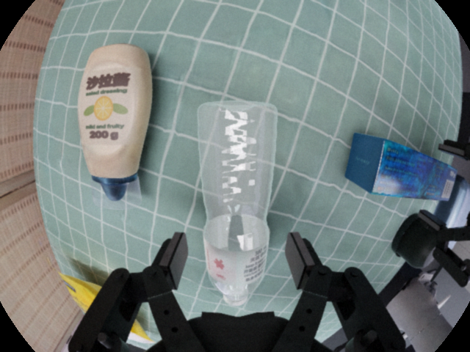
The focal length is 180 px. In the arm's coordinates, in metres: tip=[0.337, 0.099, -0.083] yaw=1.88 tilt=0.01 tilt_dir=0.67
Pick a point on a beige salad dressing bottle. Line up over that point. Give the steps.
Beige salad dressing bottle: at (124, 119)
Where the gripper would land: (236, 238)
Offset right in the image ~ -0.087 m
Offset up in the image ~ 0.090 m
Image right, in the arm's axes = (cos(yaw), sin(yaw)) = (cos(1.88), sin(1.88)) = (-0.304, 0.953)
Image up, in the arm's axes = (-sin(yaw), cos(yaw)) = (-0.953, -0.304)
Move = offset right * image right + offset up * image up = -0.087 * (-0.304, 0.953) + 0.090 * (-0.953, -0.304) = (-0.059, -0.110) m
Goal = tip + move = (0.337, 0.099) + (-0.059, -0.110) = (0.278, -0.011) m
Distance to move = sqrt((-0.059)**2 + (-0.110)**2) = 0.125 m
Lined up before the move (within 0.02 m)? 0.125 >= 0.02, so no
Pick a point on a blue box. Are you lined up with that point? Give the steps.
Blue box: at (431, 179)
Where the gripper would land: (236, 238)
Offset right in the image ~ 0.228 m
Offset up in the image ~ 0.044 m
Image right, in the arm's axes = (cos(yaw), sin(yaw)) = (cos(1.88), sin(1.88)) = (-0.304, 0.953)
Image up, in the arm's axes = (-sin(yaw), cos(yaw)) = (-0.953, -0.304)
Move = offset right * image right + offset up * image up = 0.228 * (-0.304, 0.953) + 0.044 * (-0.953, -0.304) = (-0.111, 0.204) m
Goal = tip + move = (0.337, 0.099) + (-0.111, 0.204) = (0.226, 0.303) m
Distance to move = sqrt((-0.111)**2 + 0.204**2) = 0.232 m
Lined up (within 0.02 m)? 0.232 >= 0.02, so no
